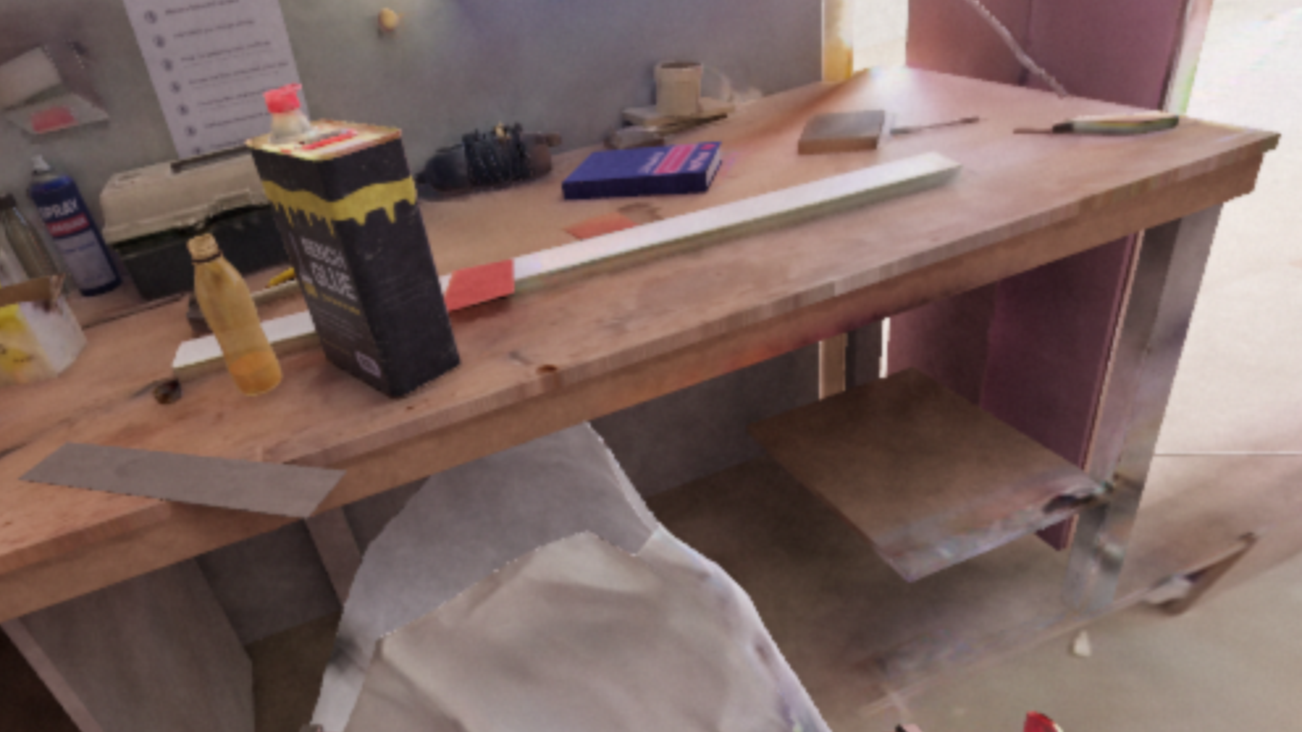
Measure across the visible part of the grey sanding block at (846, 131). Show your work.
Real size ≈ 11.3 cm
Opposite edges: (800, 135), (881, 129)
Apparent size = √((881 − 800)² + (135 − 129)²) = 81 px
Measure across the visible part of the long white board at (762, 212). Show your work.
Real size ≈ 57.6 cm
Opposite edges: (515, 276), (960, 162)
Apparent size = √((960 − 515)² + (276 − 162)²) = 459 px
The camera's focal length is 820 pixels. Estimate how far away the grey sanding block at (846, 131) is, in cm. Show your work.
Depth = focal length × real size ÷ apparent size = 820 × 11.3 ÷ 81 = 114.4 cm
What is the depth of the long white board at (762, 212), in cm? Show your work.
Depth = focal length × real size ÷ apparent size = 820 × 57.6 ÷ 459 = 102.9 cm
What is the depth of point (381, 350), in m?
0.804
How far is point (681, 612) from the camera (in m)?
0.890
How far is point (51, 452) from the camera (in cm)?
87.5
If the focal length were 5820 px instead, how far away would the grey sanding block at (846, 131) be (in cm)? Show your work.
Depth = focal length × real size ÷ apparent size = 5820 × 11.3 ÷ 81 = 811.9 cm
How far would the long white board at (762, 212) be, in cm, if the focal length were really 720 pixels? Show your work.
Depth = focal length × real size ÷ apparent size = 720 × 57.6 ÷ 459 = 90.4 cm
